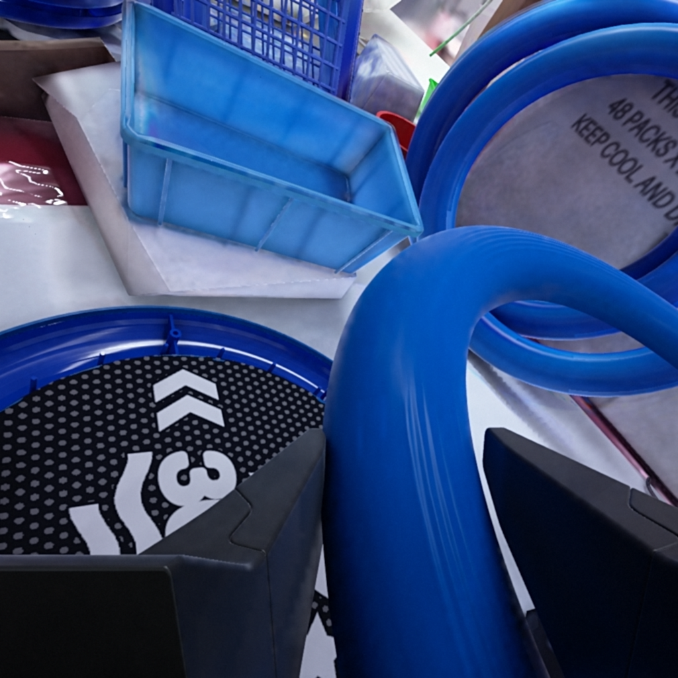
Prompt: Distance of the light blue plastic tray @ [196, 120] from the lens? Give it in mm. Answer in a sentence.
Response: The camera sees the light blue plastic tray @ [196, 120] at a depth of 345 millimetres.

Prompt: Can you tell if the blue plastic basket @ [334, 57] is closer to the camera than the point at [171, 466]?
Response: Nope

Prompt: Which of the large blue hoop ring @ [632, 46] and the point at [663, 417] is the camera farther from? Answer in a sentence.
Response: Seen from the camera, of the large blue hoop ring @ [632, 46] and the point at [663, 417] the further one is the point at [663, 417].

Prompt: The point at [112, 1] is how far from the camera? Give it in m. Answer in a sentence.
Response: The camera sees the point at [112, 1] at a depth of 0.428 metres.

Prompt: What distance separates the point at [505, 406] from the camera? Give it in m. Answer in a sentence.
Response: The camera sees the point at [505, 406] at a depth of 0.409 metres.

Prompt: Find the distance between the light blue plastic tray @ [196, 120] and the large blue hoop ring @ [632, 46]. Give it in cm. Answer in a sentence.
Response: A straight line from the light blue plastic tray @ [196, 120] to the large blue hoop ring @ [632, 46] would be 34.4 centimetres long.

